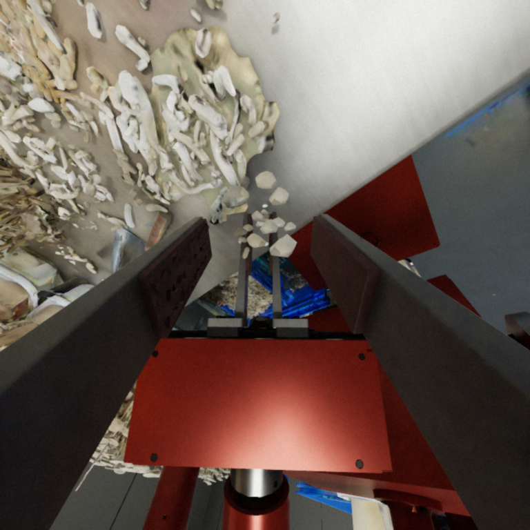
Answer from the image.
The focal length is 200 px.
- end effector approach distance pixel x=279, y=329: 1.4 cm.
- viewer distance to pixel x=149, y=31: 22.7 cm.
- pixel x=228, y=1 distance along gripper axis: 21.2 cm.
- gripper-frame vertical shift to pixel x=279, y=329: 7.5 cm down.
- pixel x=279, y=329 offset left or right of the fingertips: 1.3 cm to the right.
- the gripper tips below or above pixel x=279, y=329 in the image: Above.
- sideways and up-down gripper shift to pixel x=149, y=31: 12.8 cm to the left, 16.7 cm up.
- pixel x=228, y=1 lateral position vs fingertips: 3.4 cm to the left.
